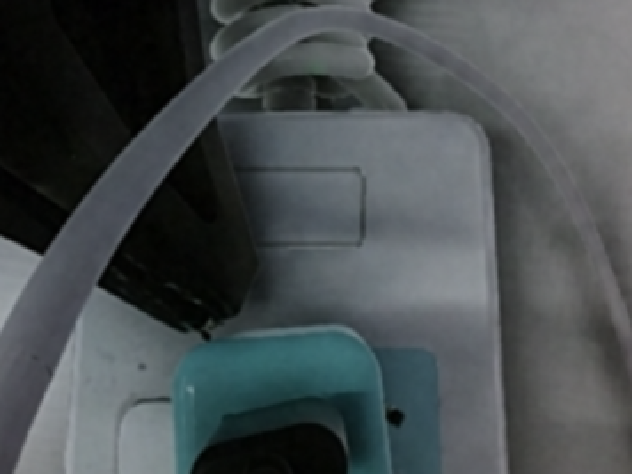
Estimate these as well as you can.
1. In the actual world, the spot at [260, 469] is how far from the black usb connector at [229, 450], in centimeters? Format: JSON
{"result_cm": 0.5}
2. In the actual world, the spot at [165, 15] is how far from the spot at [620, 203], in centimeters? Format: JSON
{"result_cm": 10.8}
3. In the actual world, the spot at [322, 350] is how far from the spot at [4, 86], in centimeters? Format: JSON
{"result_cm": 4.9}
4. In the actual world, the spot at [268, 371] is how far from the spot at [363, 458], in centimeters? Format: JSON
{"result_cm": 1.5}
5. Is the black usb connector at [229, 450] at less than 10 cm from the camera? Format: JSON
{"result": true}
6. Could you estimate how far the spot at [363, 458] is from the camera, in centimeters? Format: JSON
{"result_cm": 9.5}
